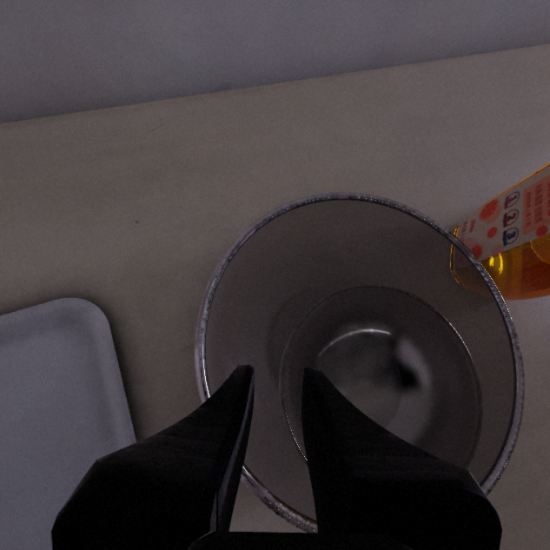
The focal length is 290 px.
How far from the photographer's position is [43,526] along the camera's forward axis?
0.648ft

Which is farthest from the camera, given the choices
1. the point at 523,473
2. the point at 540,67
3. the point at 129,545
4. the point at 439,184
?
the point at 540,67

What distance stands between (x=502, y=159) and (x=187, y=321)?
41.6 cm

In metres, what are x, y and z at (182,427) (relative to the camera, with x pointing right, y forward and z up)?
(-0.022, 0.070, -0.036)

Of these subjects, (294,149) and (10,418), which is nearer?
(10,418)

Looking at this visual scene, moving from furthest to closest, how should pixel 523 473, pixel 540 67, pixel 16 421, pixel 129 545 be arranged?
pixel 540 67, pixel 523 473, pixel 16 421, pixel 129 545

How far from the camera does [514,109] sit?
1.279 ft

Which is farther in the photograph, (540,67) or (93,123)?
(540,67)

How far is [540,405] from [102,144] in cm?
49.0

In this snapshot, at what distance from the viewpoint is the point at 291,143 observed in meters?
0.322

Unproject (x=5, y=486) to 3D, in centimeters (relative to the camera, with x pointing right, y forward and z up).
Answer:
(-18.4, 20.1, -14.4)

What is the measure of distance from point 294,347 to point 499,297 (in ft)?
0.498

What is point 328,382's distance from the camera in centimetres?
10.0

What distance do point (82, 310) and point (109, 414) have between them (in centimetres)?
8.2

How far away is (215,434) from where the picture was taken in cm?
6.8

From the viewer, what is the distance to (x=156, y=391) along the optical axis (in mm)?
233

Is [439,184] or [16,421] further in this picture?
[439,184]

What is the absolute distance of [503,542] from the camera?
0.778ft

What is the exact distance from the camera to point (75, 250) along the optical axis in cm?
25.5

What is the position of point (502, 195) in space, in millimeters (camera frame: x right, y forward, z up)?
(205, 263, 71)

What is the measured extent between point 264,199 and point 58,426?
25.3 cm

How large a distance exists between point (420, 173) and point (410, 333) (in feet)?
0.660

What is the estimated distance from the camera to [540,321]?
0.990 feet
